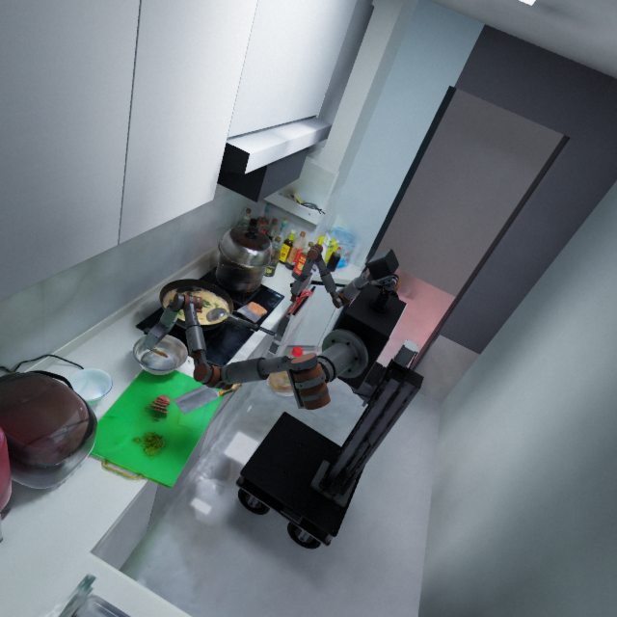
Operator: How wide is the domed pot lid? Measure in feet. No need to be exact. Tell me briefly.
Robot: 1 ft
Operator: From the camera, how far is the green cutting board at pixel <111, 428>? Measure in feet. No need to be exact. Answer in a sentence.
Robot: The green cutting board at pixel <111, 428> sits about 5 ft away.
